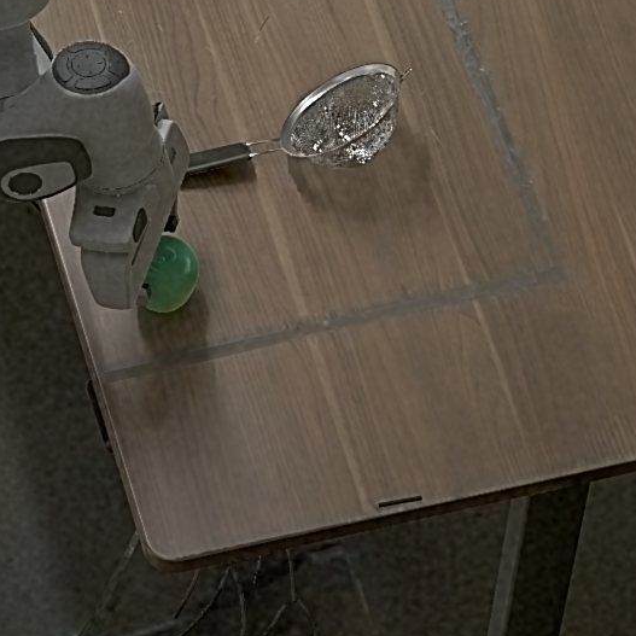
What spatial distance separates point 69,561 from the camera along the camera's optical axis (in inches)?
193.05

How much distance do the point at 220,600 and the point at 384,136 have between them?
95.1 centimetres

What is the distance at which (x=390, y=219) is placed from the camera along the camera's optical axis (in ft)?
13.580

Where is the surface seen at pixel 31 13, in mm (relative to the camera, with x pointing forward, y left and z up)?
(3670, 256, 273)

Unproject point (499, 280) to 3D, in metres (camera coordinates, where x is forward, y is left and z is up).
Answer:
(4.103, -0.183, 0.038)

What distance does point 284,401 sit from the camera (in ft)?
13.150

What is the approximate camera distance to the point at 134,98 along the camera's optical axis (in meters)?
3.805

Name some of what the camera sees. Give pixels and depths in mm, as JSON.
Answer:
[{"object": "sieve", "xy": [198, 165], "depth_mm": 4137}]

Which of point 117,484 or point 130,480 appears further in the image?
point 117,484

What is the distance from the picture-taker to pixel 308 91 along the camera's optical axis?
166.36 inches

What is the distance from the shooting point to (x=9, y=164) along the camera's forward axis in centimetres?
380.5

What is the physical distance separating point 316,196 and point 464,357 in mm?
242

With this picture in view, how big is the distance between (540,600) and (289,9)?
67.4 cm

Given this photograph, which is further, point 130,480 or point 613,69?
point 613,69

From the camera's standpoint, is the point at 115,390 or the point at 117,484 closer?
the point at 115,390

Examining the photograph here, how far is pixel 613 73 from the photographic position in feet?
13.977

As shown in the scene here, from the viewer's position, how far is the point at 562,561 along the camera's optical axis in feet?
13.699

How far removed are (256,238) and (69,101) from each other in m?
0.392
